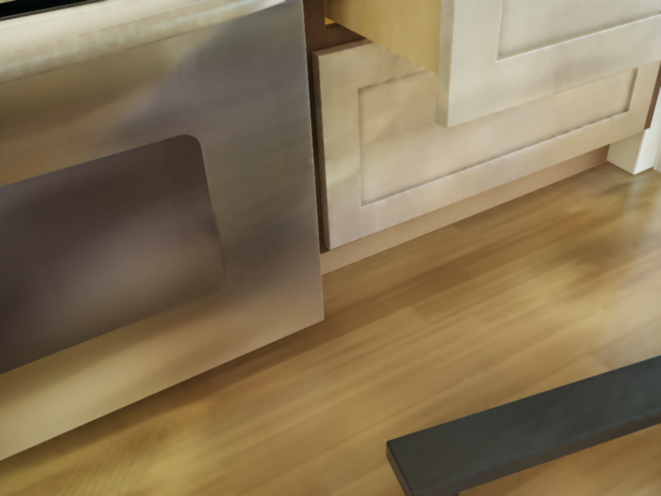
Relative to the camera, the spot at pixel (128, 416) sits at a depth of 92.9 centimeters.
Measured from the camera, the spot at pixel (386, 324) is 105.2 centimeters away.
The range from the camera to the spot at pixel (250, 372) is 98.4 centimeters.
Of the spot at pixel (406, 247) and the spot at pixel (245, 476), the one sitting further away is the spot at pixel (406, 247).
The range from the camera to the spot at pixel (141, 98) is 66.9 centimeters.
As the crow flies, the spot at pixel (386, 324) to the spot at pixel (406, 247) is 20.5 centimeters.
